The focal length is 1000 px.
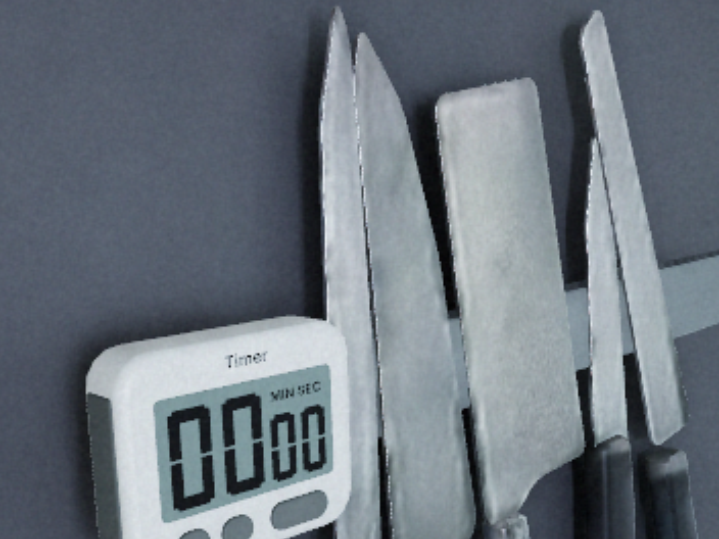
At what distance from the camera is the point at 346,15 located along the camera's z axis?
0.35 metres

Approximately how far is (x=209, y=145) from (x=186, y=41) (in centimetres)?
3.2

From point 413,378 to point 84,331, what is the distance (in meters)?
0.13

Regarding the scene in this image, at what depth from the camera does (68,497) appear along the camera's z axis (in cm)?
28.7

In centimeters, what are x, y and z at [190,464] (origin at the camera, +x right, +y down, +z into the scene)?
(-4.6, 5.3, 26.9)

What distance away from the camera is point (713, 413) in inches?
22.31

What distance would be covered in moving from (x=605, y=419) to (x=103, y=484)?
26.9cm

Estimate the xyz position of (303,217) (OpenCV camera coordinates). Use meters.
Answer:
(-0.019, -0.017, 0.345)

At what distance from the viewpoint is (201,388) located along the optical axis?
27.0cm

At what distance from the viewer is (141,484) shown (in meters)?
0.26

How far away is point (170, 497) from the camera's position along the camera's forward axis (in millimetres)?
265

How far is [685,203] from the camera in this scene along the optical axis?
526mm

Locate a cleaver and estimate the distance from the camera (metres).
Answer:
(521,444), 0.414 metres

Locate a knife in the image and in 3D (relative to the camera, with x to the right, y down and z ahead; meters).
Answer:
[652,372], at (0.142, 0.051, 0.487)

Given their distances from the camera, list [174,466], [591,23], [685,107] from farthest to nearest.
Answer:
[685,107] → [591,23] → [174,466]

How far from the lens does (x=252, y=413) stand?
282 mm

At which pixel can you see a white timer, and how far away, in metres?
(272,395), 0.286 metres

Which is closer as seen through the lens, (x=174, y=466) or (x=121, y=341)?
(x=174, y=466)

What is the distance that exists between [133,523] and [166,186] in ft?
0.34
